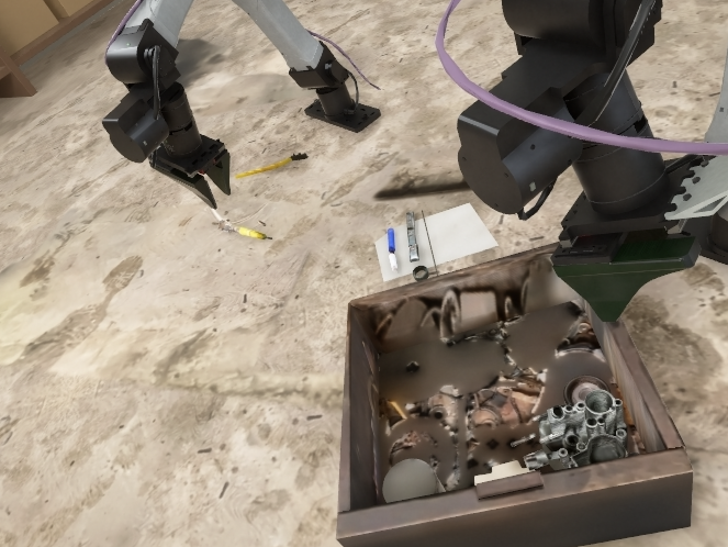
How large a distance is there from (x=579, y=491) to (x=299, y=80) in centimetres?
92.8

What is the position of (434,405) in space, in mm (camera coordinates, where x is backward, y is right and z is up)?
(-659, 79, -148)

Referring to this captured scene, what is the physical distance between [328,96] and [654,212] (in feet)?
2.895

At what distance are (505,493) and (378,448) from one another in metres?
0.196

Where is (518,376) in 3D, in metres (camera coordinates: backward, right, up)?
(-0.647, 0.171, -0.113)

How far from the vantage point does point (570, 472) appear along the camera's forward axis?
46.5 centimetres

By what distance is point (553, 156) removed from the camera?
1.199ft

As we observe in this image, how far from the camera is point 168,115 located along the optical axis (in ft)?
2.802

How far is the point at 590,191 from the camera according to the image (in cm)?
42.4

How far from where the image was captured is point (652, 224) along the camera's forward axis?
396mm

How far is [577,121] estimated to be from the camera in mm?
348

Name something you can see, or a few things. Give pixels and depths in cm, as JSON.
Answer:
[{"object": "white paper", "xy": [463, 222], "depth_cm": 87.1}]

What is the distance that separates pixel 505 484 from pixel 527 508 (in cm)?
2.3

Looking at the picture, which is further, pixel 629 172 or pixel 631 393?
pixel 631 393

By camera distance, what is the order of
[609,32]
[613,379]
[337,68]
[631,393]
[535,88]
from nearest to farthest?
[609,32] → [535,88] → [631,393] → [613,379] → [337,68]

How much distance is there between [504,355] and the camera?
672mm

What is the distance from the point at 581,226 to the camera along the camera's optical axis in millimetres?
435

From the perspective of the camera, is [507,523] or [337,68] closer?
[507,523]
